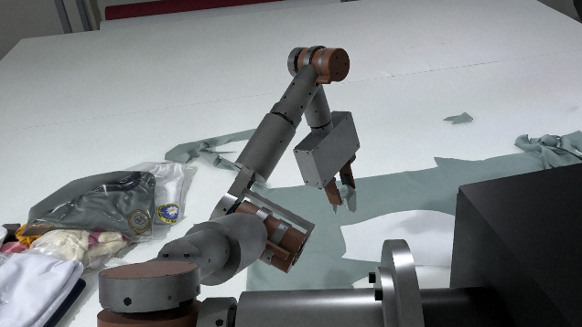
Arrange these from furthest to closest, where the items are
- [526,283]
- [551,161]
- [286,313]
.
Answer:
1. [551,161]
2. [286,313]
3. [526,283]

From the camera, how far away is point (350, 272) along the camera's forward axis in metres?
1.114

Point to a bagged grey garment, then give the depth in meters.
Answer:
(90, 204), 1.268 meters

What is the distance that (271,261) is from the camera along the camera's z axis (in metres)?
0.803

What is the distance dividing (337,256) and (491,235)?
749mm

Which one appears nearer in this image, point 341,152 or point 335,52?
point 335,52

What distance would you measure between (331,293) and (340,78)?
0.521 meters

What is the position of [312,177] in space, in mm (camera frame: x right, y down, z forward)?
(40, 26, 1012)

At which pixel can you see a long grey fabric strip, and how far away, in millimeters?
[197,147], 1605 millimeters

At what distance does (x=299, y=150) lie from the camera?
98.9 cm

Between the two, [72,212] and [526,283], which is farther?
[72,212]

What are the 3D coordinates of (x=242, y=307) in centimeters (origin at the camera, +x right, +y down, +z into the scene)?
(-3.9, 11.7, 44.5)

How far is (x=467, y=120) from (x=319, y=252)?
715 mm

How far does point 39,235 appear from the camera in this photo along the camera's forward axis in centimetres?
123.9

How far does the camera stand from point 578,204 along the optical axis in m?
0.440

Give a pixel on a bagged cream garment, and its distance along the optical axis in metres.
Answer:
(106, 245), 1.211 metres

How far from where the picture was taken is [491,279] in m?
0.441

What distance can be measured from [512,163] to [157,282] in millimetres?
1187

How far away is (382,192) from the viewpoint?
1.344m

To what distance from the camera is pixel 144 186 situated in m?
1.370
